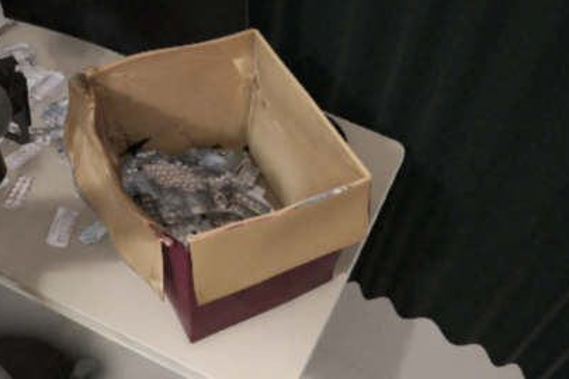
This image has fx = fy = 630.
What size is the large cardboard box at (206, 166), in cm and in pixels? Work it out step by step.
Actual size ≈ 49.7 cm
Opposite edges: (122, 58), (306, 293)
Size in the image = sqrt((306 - 122)^2 + (293 - 58)^2) = 298 px
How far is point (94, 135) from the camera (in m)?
0.912
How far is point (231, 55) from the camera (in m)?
1.121
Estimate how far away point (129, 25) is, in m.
1.286
